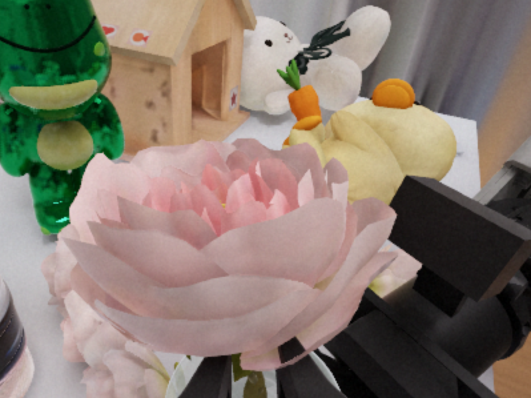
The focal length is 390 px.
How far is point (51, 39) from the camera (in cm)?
29.1
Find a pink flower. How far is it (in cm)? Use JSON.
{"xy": [257, 237], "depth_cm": 7.8}
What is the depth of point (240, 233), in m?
0.078
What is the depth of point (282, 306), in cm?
7.7
